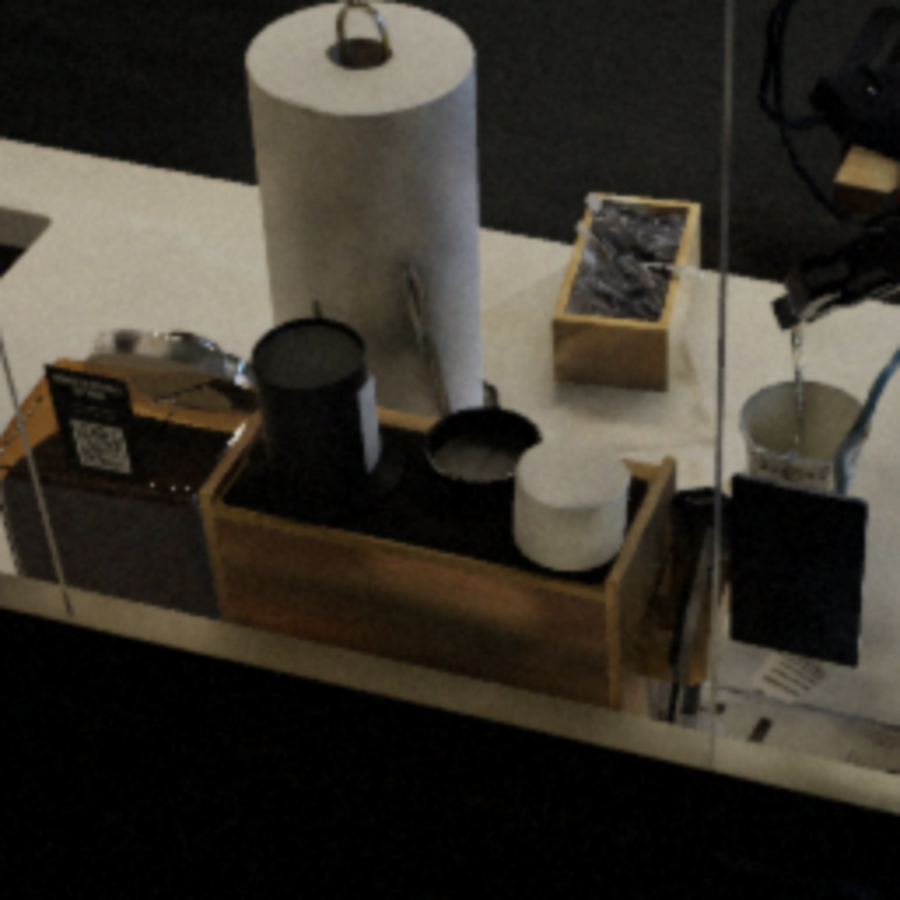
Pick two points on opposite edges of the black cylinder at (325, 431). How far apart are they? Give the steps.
Actual span ~ 11.6 cm
Endpoints: (325, 319), (325, 521)
Span in pixels = 521 - 319 = 202 px
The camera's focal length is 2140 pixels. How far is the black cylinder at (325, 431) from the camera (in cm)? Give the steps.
Distance = focal length * actual span / span in pixels = 2140 * 11.6 / 202 = 122.9 cm
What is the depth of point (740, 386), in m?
1.64
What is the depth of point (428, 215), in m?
1.38
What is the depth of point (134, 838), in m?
1.31
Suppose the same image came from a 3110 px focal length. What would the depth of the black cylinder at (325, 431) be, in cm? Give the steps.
Distance = focal length * actual span / span in pixels = 3110 * 11.6 / 202 = 178.6 cm
